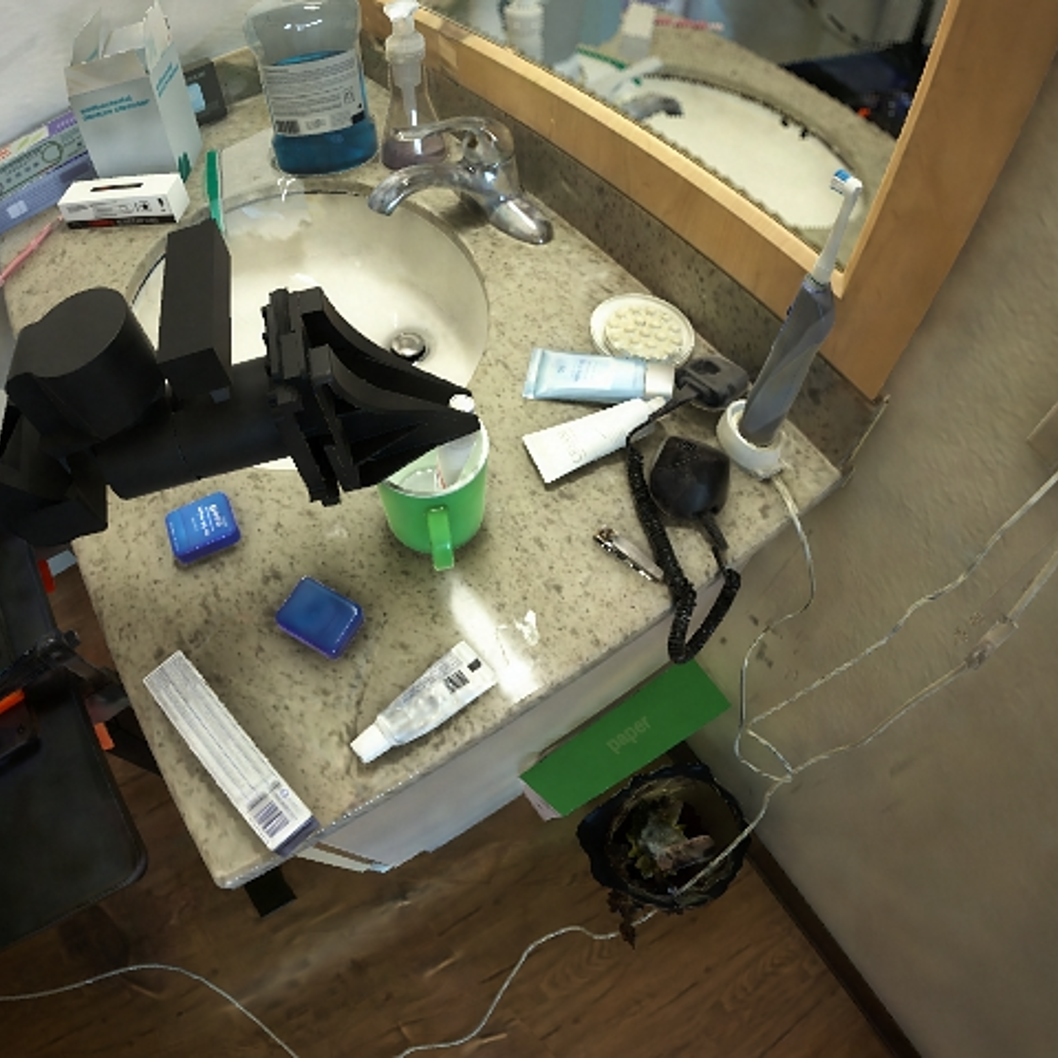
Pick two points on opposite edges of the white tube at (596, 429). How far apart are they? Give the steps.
Real span ≈ 9.6 cm
Edge pixels: (534, 460), (648, 405)
Apparent span = √((648 - 534)² + (460 - 405)²) = 127 px
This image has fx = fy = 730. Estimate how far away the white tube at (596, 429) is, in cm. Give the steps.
Distance = focal length × real span / apparent span = 730 × 9.6 / 127 = 55.2 cm
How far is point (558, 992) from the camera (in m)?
1.05
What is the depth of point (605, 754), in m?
0.86
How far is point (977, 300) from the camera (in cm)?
35.9
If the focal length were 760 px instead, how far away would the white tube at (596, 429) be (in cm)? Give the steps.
Distance = focal length × real span / apparent span = 760 × 9.6 / 127 = 57.4 cm
